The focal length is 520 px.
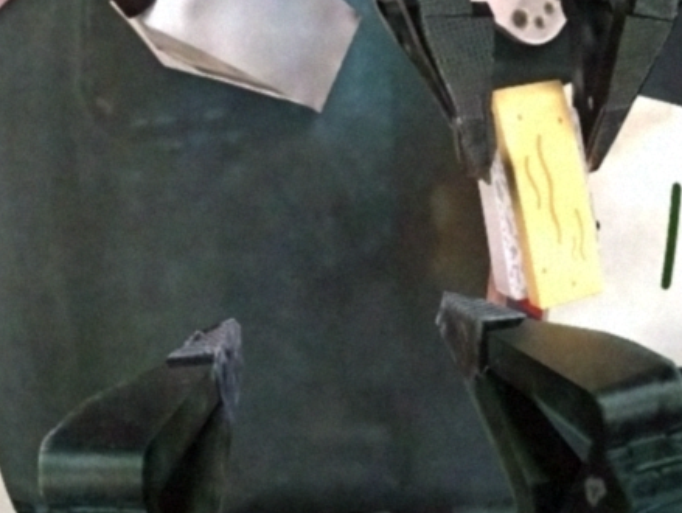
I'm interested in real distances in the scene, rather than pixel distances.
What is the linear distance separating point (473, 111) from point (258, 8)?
169mm

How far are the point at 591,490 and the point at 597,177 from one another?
0.670 ft

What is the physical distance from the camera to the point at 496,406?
4.62 inches

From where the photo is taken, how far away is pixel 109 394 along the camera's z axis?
0.093m

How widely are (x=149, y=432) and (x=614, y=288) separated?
0.815ft

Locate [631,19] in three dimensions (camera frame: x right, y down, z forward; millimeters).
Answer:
(84, -70, 124)

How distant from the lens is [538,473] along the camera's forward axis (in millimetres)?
103

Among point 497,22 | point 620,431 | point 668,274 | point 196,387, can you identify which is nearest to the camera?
point 620,431

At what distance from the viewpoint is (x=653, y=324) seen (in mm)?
254

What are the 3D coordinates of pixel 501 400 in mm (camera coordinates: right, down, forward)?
(39, 34, 118)

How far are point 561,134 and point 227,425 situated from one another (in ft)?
0.440

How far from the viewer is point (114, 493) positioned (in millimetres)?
69

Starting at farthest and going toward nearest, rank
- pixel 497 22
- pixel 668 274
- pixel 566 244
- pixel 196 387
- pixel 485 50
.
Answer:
pixel 497 22
pixel 668 274
pixel 566 244
pixel 485 50
pixel 196 387

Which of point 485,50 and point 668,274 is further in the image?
point 668,274

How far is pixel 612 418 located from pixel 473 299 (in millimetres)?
58

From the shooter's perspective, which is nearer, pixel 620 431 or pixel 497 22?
pixel 620 431

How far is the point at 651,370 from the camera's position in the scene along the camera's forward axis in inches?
3.09

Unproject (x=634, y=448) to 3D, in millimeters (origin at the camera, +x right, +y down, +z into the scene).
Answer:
(51, 31, 74)

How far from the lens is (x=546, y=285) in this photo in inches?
6.35

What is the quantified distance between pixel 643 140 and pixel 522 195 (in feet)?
0.458

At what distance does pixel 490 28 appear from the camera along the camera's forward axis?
12.6 cm

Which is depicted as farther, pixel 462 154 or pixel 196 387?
pixel 462 154

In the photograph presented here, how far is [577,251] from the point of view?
16.1 cm
